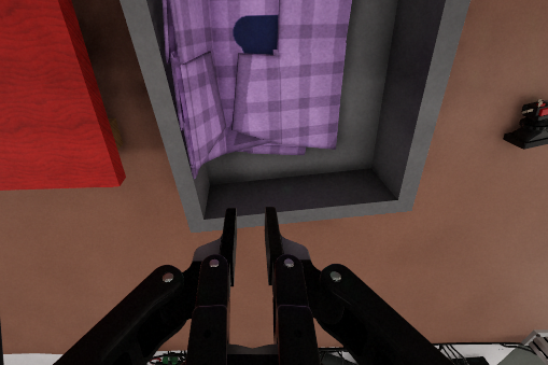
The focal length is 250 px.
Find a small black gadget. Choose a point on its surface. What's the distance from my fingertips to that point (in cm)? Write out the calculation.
Where the fingertips would meet: pixel (250, 220), depth: about 15.3 cm
Small black gadget: pixel (537, 134), depth: about 34.0 cm
Ahead = object depth - fingertip depth = 34.0 - 15.3 = 18.7 cm
Right of the fingertips: about 39.2 cm
Down from the fingertips: about -6.4 cm
Total distance = sqrt(ahead^2 + right^2 + down^2) = sqrt(18.7^2 + 39.2^2 + (-6.4)^2) = 43.9 cm
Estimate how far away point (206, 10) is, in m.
0.262
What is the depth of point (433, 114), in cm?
26.6
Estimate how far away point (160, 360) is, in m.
0.679
